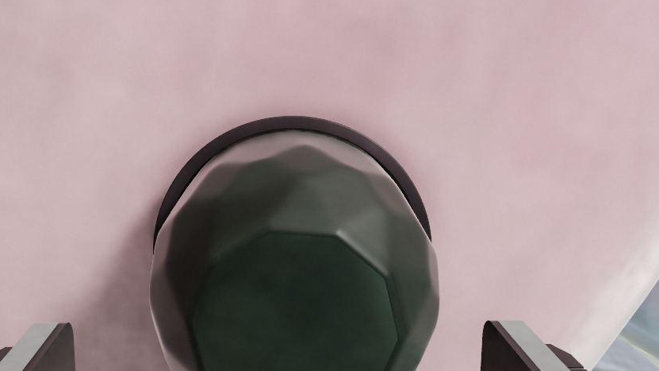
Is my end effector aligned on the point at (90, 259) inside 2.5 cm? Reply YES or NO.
NO
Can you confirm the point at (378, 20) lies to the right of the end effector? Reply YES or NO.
YES
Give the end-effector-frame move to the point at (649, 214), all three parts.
Right by 11.8 cm, up by 1.4 cm and forward by 7.0 cm
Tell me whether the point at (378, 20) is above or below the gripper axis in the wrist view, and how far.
Up by 7.4 cm
